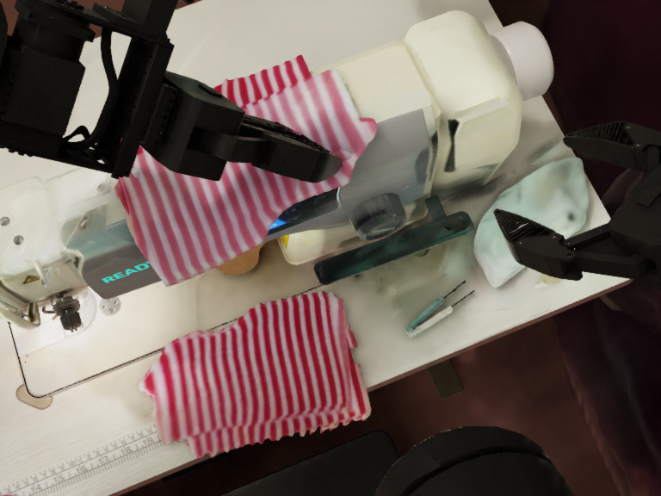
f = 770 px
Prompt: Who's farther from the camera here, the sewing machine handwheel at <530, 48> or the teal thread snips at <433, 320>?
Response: The teal thread snips

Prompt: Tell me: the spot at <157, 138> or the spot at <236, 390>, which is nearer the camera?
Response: The spot at <157, 138>

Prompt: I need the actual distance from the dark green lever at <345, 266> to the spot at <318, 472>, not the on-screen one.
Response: 56.0 centimeters

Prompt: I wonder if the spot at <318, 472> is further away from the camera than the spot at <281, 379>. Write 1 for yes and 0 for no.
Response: 1

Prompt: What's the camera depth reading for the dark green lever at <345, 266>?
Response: 82.7 centimeters

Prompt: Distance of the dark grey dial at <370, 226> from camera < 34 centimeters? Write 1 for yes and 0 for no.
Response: 0

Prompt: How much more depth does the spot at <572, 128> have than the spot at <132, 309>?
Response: 84.3 centimeters

